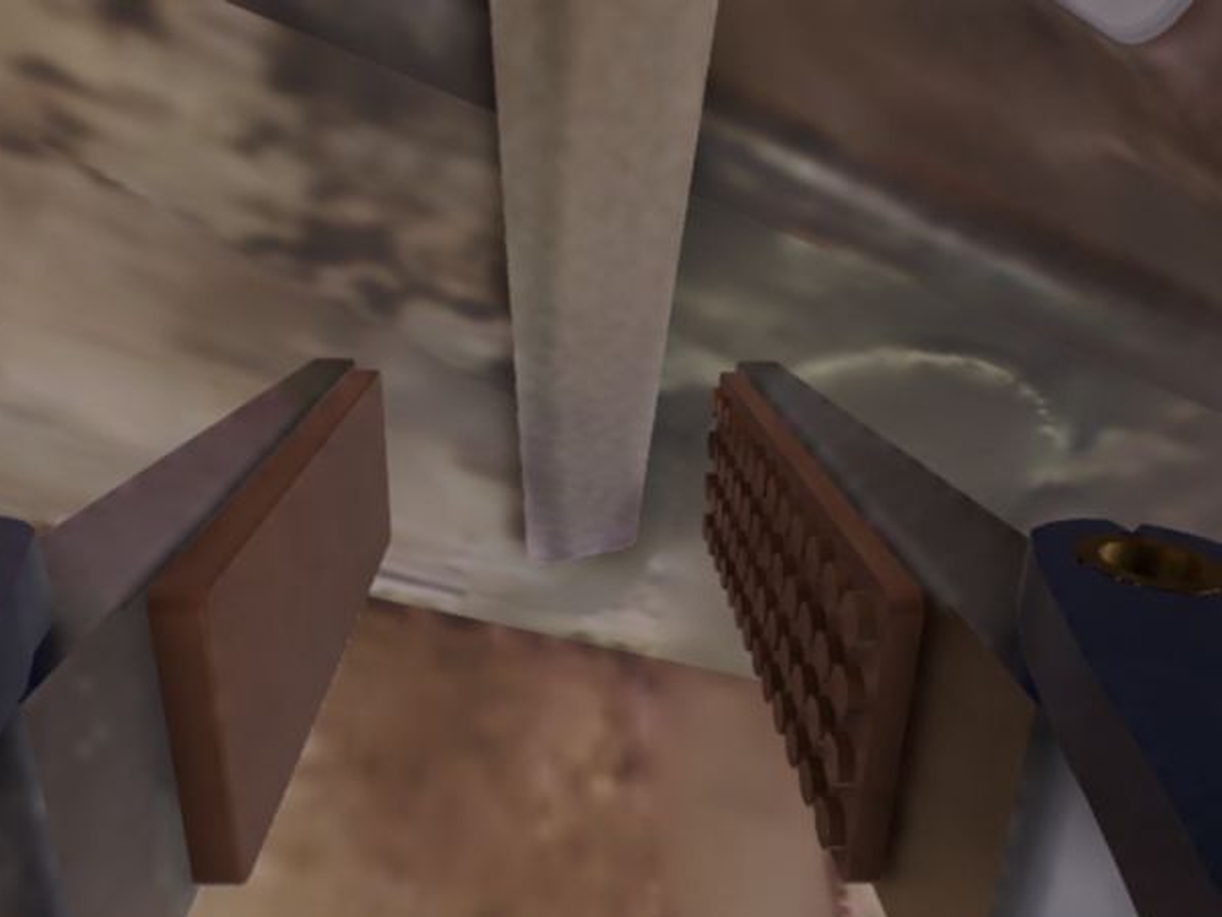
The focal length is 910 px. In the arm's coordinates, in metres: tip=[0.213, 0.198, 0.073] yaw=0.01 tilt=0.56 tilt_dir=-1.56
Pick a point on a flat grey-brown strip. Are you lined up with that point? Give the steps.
Flat grey-brown strip: at (592, 62)
Where the gripper would land: (550, 202)
Error right in the image ~ 0.005 m
Error up in the image ~ 0.021 m
Image right, in the arm's axes = (cos(yaw), sin(yaw)) = (cos(0.01), sin(0.01)) = (1.000, 0.010)
Image up, in the arm's axes = (-sin(yaw), cos(yaw)) = (-0.010, 1.000)
Move = error right * image right + error up * image up = 0.005 * (1.000, 0.010) + 0.021 * (-0.010, 1.000) = (0.005, 0.021) m
Goal = tip + move = (0.213, 0.198) + (0.005, 0.021) = (0.218, 0.219) m
Length of the move = sqrt(0.005**2 + 0.021**2) = 0.022 m
Lined up (within 0.02 m)? 0.022 >= 0.02, so no
